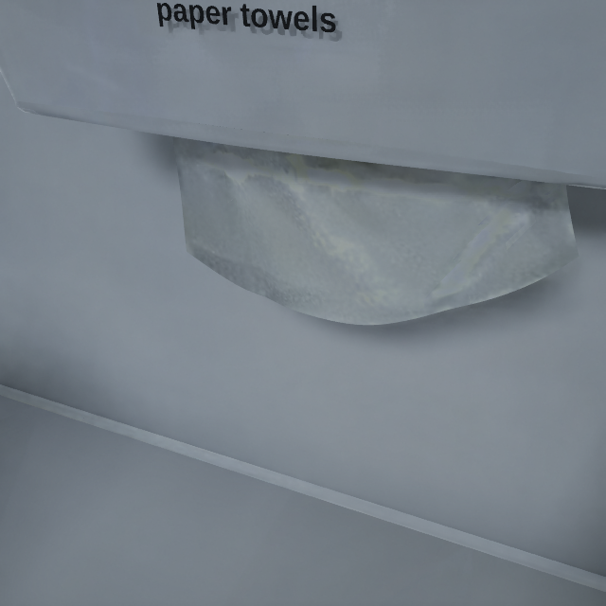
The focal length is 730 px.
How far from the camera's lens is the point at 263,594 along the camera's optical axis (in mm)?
408

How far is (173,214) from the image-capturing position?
1.325ft

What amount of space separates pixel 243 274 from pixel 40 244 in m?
0.207

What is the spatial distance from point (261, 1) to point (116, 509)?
0.367m

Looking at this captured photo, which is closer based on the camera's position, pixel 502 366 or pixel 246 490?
pixel 502 366

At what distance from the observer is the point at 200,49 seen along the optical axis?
0.641ft

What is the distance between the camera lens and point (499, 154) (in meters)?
0.184

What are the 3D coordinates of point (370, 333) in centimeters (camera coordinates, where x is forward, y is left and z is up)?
(38.8, -3.6, -1.6)

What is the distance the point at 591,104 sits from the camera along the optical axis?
6.67 inches

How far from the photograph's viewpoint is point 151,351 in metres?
0.472

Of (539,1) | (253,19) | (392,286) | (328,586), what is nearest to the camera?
(539,1)

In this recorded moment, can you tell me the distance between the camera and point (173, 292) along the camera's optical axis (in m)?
0.435

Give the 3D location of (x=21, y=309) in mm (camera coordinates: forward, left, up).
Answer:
(507, 197, -4)

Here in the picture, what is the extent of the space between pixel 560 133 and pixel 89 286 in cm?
35.2

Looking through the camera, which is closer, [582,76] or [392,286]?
[582,76]

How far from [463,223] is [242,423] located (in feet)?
0.865

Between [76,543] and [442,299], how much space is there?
0.967 ft

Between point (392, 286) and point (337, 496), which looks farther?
point (337, 496)

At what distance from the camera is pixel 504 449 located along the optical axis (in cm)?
39.0

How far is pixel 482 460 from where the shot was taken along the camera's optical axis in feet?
1.314

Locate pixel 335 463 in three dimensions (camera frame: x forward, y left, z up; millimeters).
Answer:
(452, -20, -100)

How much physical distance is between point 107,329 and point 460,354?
0.236m

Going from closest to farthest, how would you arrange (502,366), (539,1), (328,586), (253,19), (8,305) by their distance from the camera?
(539,1)
(253,19)
(502,366)
(328,586)
(8,305)
